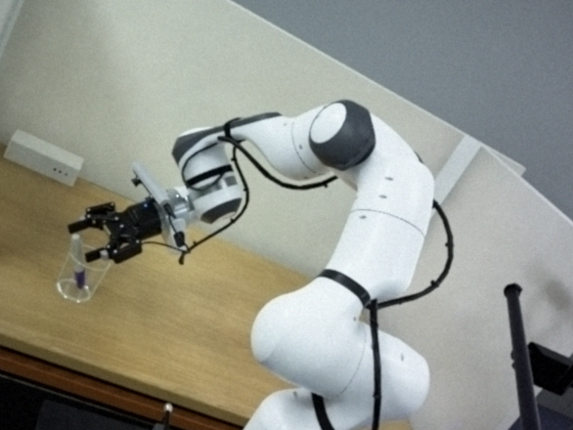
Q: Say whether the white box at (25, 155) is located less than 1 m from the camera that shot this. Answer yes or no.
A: no
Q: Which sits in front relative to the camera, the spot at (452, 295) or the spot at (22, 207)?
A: spot at (22, 207)
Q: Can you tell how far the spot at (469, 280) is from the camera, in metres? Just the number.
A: 1.76
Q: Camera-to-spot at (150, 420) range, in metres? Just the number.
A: 1.35
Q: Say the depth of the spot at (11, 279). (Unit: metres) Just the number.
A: 1.31
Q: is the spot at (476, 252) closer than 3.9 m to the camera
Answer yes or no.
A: yes
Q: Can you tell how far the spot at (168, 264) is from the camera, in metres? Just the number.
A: 1.68
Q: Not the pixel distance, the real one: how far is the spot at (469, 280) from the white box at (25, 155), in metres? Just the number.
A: 1.16
